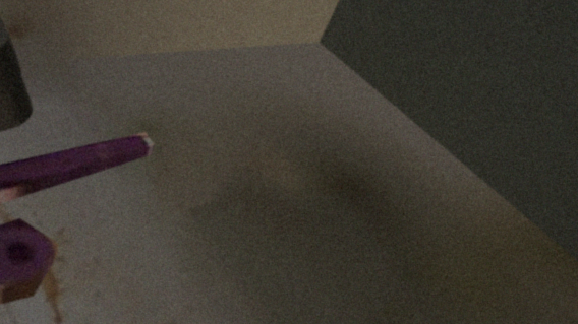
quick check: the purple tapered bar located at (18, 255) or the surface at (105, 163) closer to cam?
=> The purple tapered bar located at (18, 255).
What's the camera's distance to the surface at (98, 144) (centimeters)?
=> 29.2 cm.
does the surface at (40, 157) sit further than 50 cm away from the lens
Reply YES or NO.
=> NO.
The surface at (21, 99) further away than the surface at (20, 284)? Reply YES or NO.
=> NO.
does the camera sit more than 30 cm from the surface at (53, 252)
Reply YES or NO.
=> NO.
